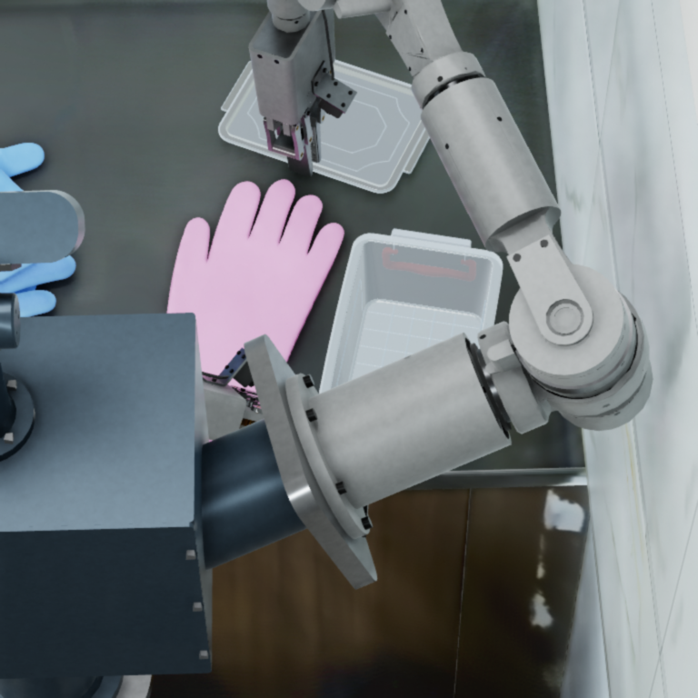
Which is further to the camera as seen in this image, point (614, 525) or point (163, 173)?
point (163, 173)

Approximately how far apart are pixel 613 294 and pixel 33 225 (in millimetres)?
373

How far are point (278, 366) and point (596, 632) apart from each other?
2.371 feet

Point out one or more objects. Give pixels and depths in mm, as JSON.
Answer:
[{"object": "pink glove", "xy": [227, 289], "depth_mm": 2209}]

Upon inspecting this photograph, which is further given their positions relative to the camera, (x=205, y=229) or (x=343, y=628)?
(x=343, y=628)

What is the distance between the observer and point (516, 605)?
2368 mm

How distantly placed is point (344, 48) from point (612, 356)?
0.968 m

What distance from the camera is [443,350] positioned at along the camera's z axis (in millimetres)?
1549

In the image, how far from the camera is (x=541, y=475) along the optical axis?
2122 mm

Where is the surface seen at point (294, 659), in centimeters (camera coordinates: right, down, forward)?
(-5.8, 32.6, 245.9)

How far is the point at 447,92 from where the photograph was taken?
1.670 m

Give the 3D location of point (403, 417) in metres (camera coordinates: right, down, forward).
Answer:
(0.036, 0.045, 1.534)

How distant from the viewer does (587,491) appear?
2.172 meters

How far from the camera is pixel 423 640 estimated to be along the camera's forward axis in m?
2.429

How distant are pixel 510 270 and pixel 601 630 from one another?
0.353m

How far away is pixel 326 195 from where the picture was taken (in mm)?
2285

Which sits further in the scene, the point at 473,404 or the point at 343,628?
the point at 343,628

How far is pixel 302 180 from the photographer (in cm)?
229.6
